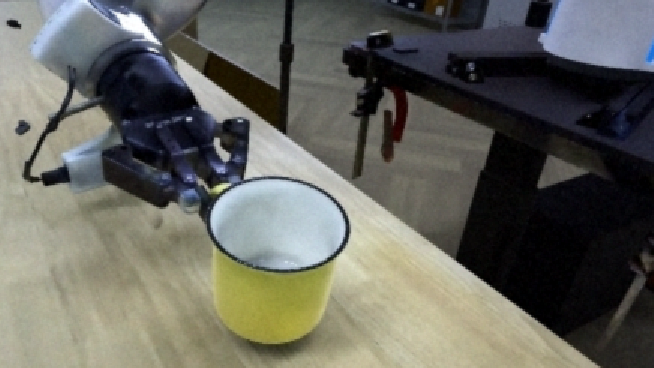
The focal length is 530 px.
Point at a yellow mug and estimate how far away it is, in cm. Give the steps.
Pixel: (251, 229)
Edge pixels: (272, 175), (291, 340)
Span in pixels = √((291 − 272)² + (340 − 175)²) = 166 px
True span ≈ 11.9 cm
Depth = focal length × true span ÷ span in pixels = 530 × 11.9 ÷ 166 = 38.0 cm
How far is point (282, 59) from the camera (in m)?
1.22
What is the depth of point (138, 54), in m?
0.45
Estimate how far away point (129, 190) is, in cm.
41.5
